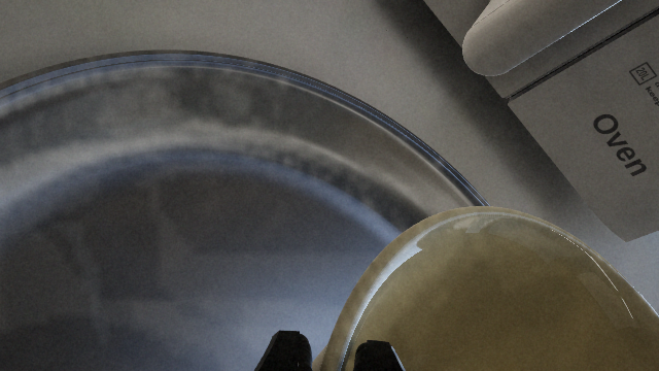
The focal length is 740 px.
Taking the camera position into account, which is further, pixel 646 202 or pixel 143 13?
pixel 646 202

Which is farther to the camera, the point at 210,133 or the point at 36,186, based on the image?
the point at 210,133

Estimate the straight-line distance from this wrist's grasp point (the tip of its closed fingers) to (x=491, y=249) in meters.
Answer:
0.055

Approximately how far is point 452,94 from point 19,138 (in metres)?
0.188

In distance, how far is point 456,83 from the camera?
1.021ft

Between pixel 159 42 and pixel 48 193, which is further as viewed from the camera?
pixel 159 42

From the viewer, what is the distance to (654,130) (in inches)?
10.54

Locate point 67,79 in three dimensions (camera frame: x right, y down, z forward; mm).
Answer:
(-59, -24, 168)

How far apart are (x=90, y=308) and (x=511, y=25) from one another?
0.494 feet

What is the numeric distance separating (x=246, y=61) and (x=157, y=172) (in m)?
0.040

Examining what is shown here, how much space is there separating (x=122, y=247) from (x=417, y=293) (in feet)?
0.239

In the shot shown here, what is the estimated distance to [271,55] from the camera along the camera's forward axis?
24.5cm

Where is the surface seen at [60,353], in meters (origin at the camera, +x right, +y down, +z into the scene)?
(-0.059, 0.037, 0.161)

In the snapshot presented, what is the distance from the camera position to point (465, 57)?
24.6 centimetres

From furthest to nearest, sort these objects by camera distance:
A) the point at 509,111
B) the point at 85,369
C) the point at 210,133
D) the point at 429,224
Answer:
the point at 509,111 > the point at 210,133 > the point at 85,369 > the point at 429,224

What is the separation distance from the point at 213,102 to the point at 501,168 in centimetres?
14.7

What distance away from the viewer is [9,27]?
18.7 centimetres

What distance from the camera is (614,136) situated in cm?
27.6

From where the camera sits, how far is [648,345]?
0.179 m

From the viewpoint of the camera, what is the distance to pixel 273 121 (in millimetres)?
220

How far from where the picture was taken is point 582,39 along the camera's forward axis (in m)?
0.261

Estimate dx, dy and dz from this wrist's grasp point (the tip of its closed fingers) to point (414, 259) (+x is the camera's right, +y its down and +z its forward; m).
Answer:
(0.016, -0.019, 0.016)

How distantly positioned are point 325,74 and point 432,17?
84mm

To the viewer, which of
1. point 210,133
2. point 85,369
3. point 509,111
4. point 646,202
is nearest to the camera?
point 85,369

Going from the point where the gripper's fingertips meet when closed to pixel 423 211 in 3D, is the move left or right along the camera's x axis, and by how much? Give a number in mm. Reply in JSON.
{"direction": "right", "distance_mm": 32}

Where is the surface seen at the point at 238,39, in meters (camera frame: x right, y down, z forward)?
(-0.029, -0.047, 0.238)
